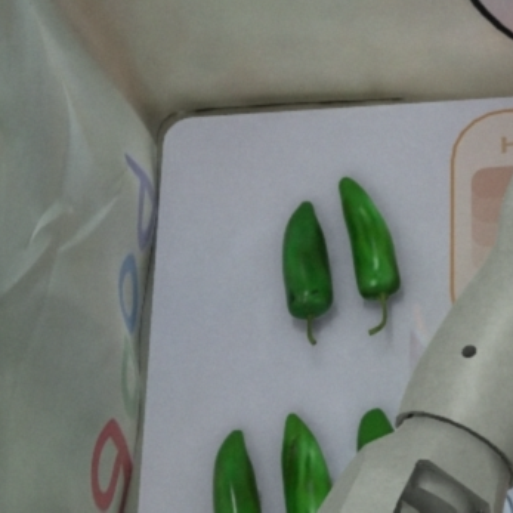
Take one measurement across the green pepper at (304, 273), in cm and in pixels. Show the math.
Physical size: about 4.4 cm
Edges: (282, 276), (330, 270)
Size in pixels = sqrt((330 - 282)^2 + (276 - 270)^2) = 48 px
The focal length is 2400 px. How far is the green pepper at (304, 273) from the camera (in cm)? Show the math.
Depth = focal length * physical size / size in pixels = 2400 * 4.4 / 48 = 220.0 cm
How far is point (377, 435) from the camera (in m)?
2.057
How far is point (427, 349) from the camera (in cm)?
165.6
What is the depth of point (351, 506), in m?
1.570
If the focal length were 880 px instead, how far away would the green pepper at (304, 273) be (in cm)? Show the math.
Depth = focal length * physical size / size in pixels = 880 * 4.4 / 48 = 80.7 cm
